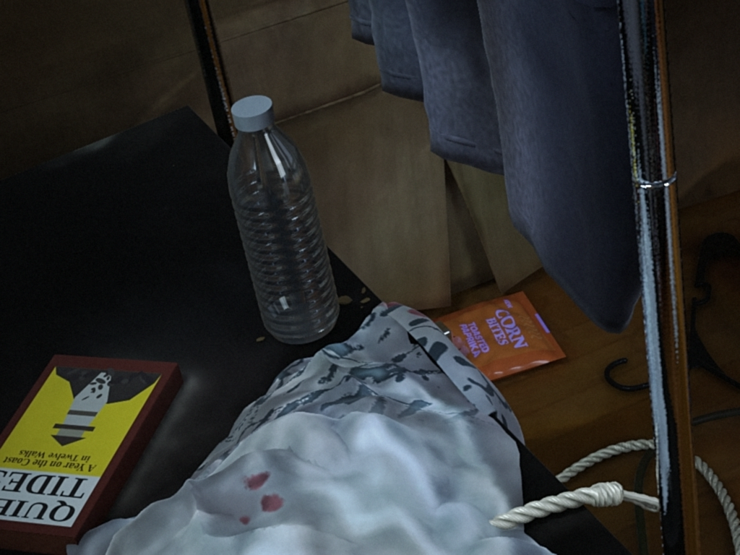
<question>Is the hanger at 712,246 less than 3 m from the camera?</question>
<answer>Yes.</answer>
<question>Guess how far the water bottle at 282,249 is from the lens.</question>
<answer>Approx. 1.23 m.</answer>
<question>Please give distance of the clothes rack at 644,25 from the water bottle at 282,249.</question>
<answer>Approx. 0.46 m.</answer>
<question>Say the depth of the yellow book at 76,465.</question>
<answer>Approx. 1.19 m.</answer>
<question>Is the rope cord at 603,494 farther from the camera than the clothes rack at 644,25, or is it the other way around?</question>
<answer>The rope cord.</answer>
